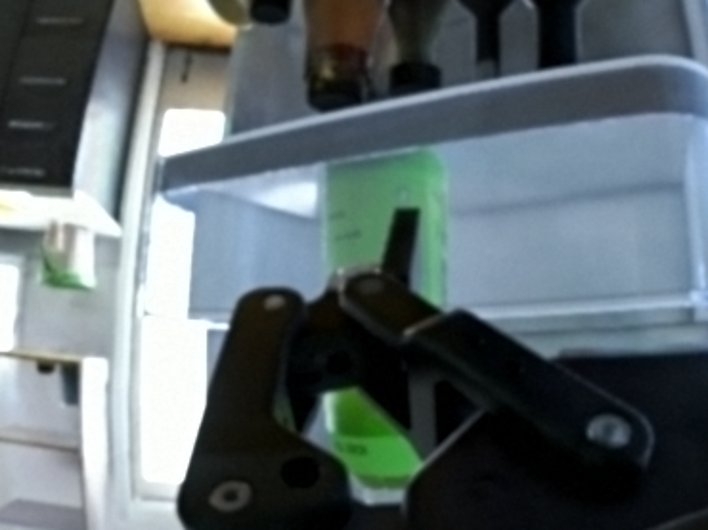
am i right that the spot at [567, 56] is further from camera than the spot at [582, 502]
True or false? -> true
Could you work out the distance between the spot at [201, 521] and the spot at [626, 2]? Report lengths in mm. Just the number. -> 457
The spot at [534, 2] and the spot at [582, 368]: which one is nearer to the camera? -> spot at [582, 368]
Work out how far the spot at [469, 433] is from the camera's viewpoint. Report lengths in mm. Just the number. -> 81
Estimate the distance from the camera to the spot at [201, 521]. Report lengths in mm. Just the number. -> 69
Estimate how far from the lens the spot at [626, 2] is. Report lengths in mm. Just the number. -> 389
